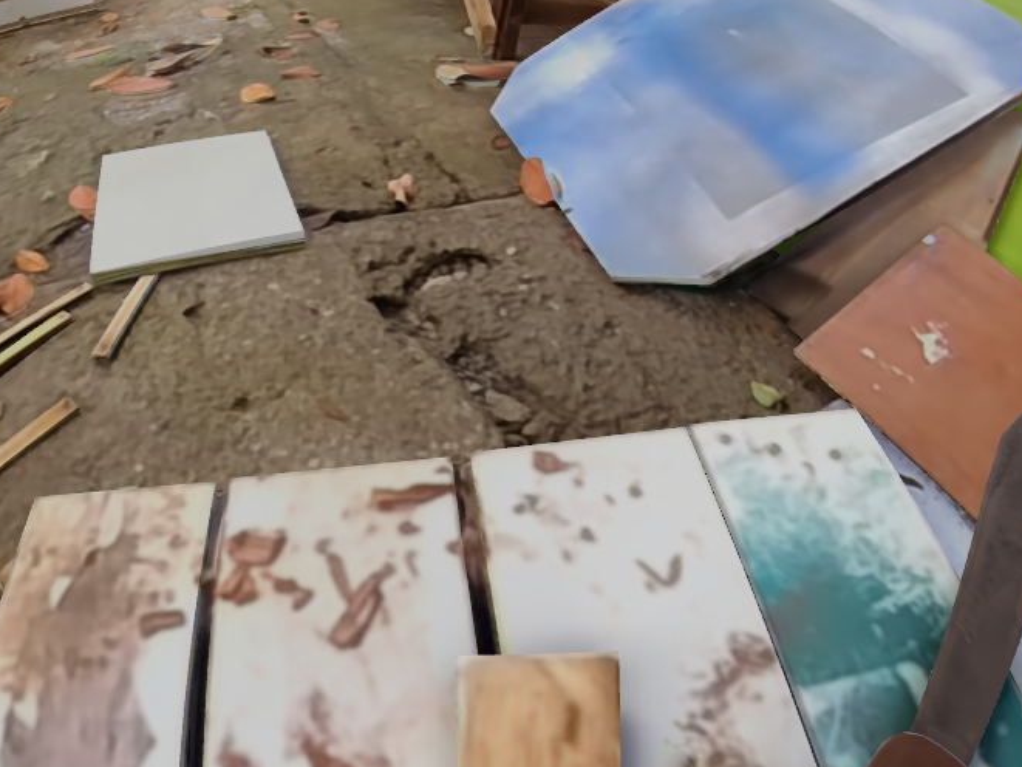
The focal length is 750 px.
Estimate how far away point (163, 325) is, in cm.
76.3
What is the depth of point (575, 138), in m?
1.094
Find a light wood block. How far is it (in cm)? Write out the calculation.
Location: (520, 710)
Opposite edges: (458, 750), (620, 750)
Size in the image = 620 - 458 = 162 px
True size ≈ 3.9 cm
Depth = focal length · true size / size in the image = 750 · 3.9 / 162 = 18.1 cm
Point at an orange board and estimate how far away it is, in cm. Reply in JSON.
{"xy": [951, 384], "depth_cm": 75.7}
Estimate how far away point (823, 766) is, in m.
0.190
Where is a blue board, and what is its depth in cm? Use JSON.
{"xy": [645, 161], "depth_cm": 99.8}
